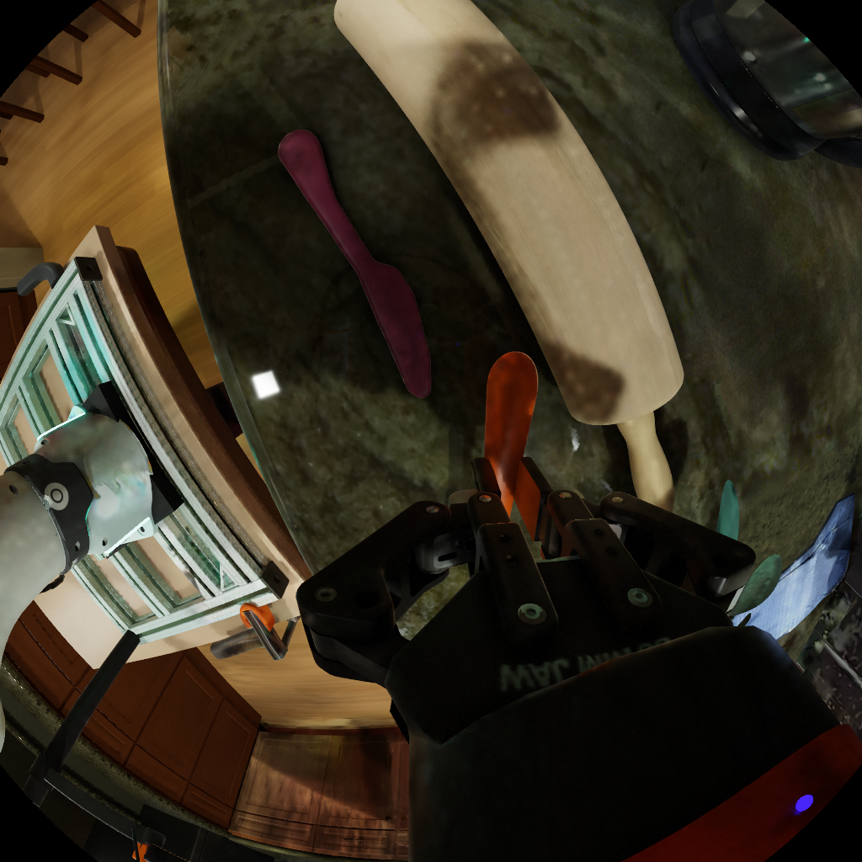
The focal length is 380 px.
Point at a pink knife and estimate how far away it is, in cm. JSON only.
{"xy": [387, 297], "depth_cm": 18.4}
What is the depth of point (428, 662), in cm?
6.3
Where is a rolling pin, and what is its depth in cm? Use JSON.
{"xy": [588, 329], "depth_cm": 13.6}
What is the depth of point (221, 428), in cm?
43.1
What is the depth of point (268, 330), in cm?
19.1
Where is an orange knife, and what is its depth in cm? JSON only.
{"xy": [513, 382], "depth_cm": 14.9}
